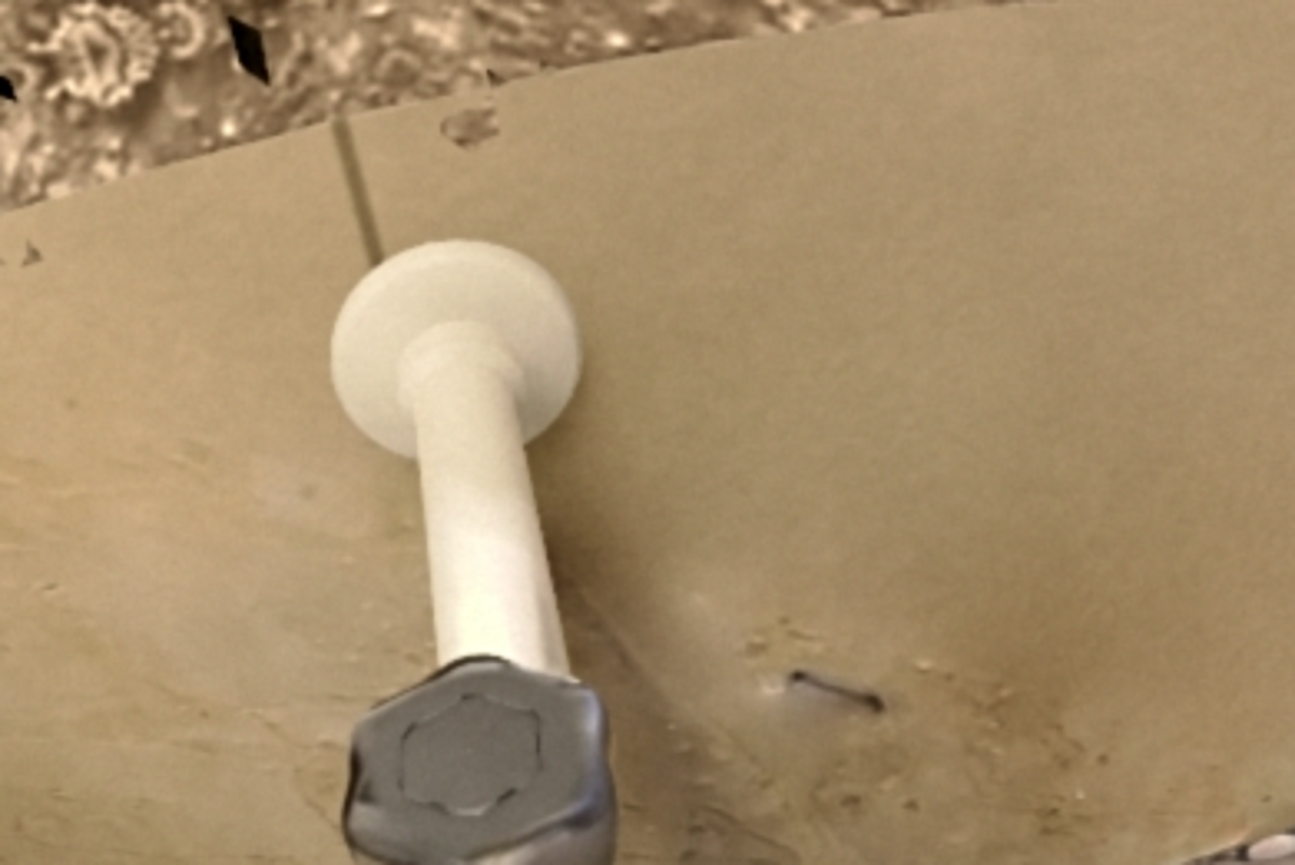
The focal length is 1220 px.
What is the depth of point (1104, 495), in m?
0.299
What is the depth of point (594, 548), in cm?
28.9
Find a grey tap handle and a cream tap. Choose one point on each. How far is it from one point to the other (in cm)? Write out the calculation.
Grey tap handle: pixel (481, 797), depth: about 12.1 cm
Cream tap: pixel (491, 372), depth: about 23.1 cm
Offset across the image: about 5.7 cm
Depth offset = 23.1 - 12.1 = 11.0 cm
Distance = sqrt(offset across the image^2 + depth offset^2) = sqrt(5.7^2 + 11.0^2) = 12.4 cm
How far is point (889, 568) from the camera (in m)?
0.305
